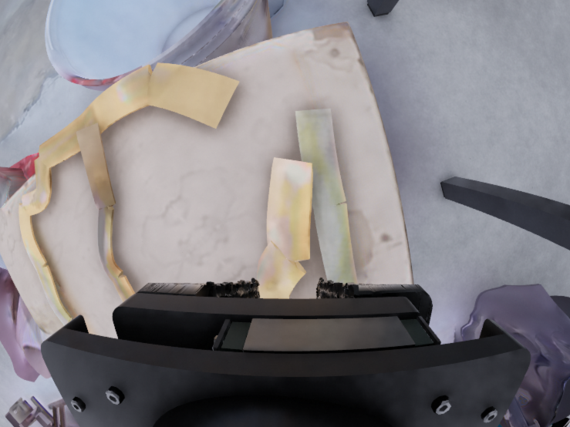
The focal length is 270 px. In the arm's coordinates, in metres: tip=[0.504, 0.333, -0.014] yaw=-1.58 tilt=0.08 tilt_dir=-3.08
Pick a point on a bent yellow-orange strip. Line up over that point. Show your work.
Bent yellow-orange strip: pixel (280, 221)
Spot straight below the gripper: (289, 283)
Gap right in the image ≈ -0.004 m
Gap up in the image ≈ 0.036 m
Image right, in the arm's axes = (cos(yaw), sin(yaw)) = (cos(-1.58), sin(-1.58)) = (-0.009, -1.000)
Image up, in the arm's axes = (-sin(yaw), cos(yaw)) = (1.000, -0.009)
Move = gap right × image right + gap up × image up = -0.004 × (-0.009, -1.000) + 0.036 × (1.000, -0.009) = (0.036, 0.004) m
Target = tip + move = (0.504, 0.333) + (0.036, 0.004) = (0.540, 0.337) m
Distance to move = √(0.036² + 0.004²) = 0.036 m
Lined up already (within 0.02 m)? 0.036 ≥ 0.02, so no
